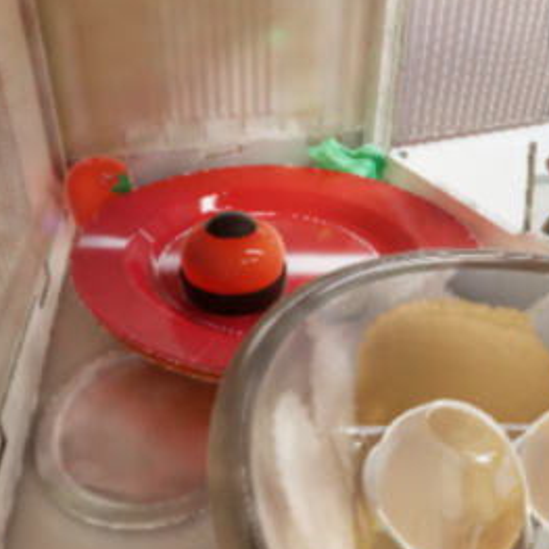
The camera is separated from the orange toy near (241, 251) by 26.2 cm.
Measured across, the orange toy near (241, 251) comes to 5.9 cm.
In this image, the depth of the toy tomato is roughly 37.1 cm.
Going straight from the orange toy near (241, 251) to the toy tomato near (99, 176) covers 15.8 cm.
